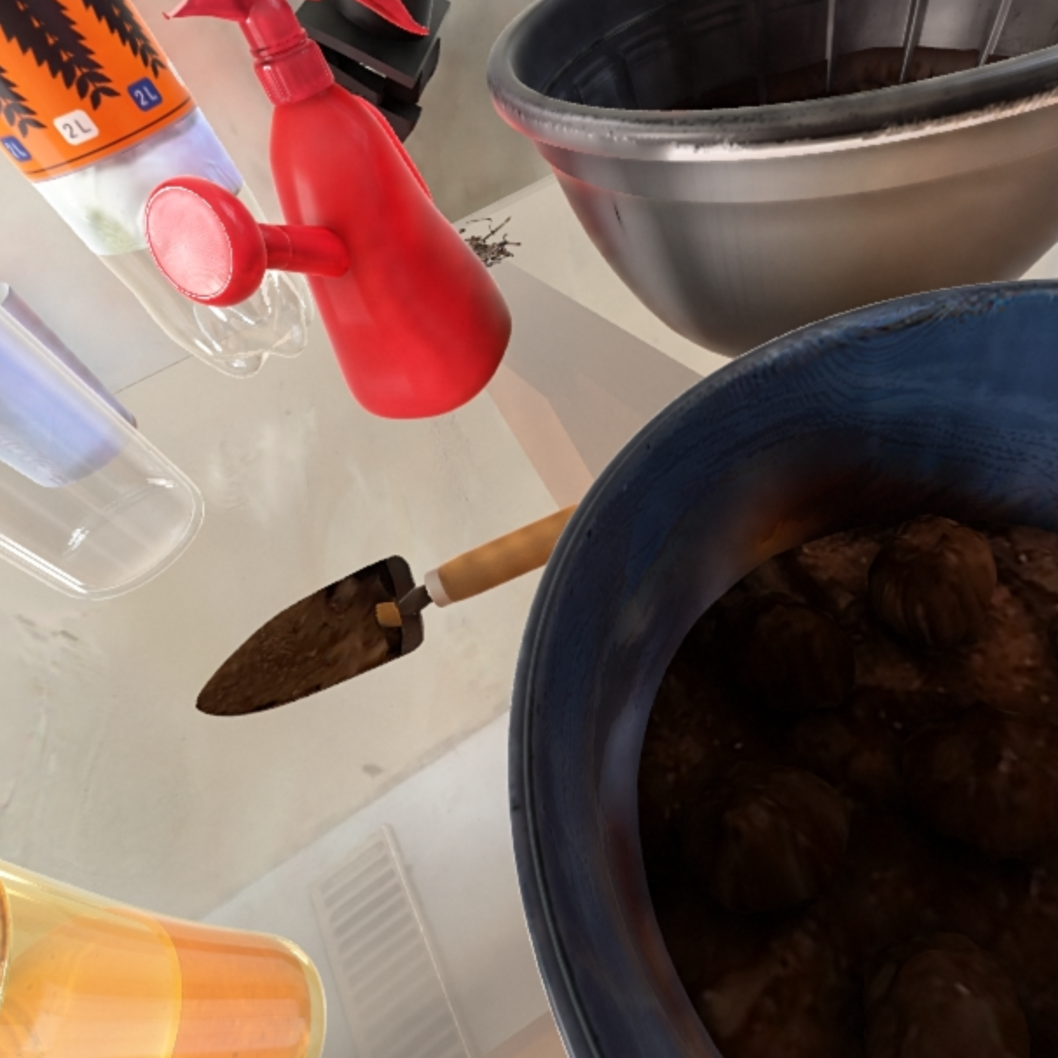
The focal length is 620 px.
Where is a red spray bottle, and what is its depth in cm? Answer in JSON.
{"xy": [339, 233], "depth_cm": 30.6}
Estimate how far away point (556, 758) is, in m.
0.096
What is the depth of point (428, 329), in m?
0.343
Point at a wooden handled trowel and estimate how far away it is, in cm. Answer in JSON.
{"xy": [358, 636], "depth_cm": 28.8}
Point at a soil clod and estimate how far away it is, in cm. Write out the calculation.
Location: (940, 563)
Endpoints: (906, 638), (962, 525)
Size in pixels = √((962 - 906)² + (638 - 525)²) = 126 px
Real size ≈ 3.0 cm
Distance = focal length · real size / size in pixels = 620 · 3.0 / 126 = 14.8 cm
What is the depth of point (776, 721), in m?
0.147
